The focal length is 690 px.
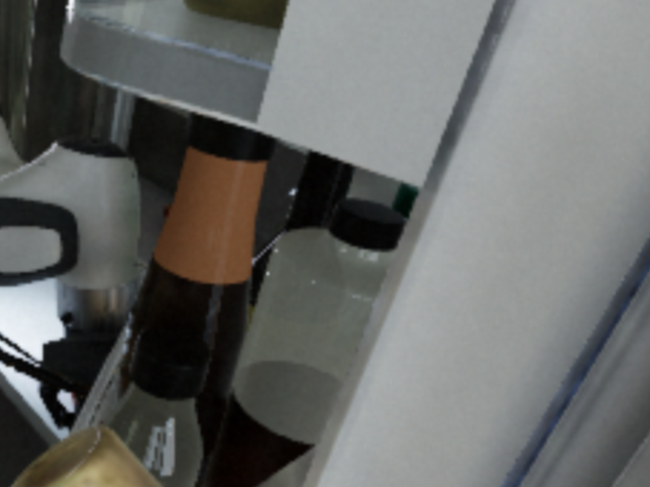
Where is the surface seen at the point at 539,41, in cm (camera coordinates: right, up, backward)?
(3.2, 3.3, -14.1)

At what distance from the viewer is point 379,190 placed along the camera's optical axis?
0.514 metres

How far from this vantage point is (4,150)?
2.163ft

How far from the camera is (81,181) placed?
595 millimetres

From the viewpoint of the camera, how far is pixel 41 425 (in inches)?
23.48

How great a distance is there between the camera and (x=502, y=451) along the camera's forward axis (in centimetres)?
16.6

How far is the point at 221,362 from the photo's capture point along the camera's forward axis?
0.316 meters

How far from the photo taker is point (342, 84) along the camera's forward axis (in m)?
0.151

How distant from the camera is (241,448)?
0.349m

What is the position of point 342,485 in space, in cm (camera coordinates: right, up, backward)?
(0.3, -6.0, -17.3)

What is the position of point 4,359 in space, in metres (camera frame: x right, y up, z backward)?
(-0.218, -0.077, -0.430)

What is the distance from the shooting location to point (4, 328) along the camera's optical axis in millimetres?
935
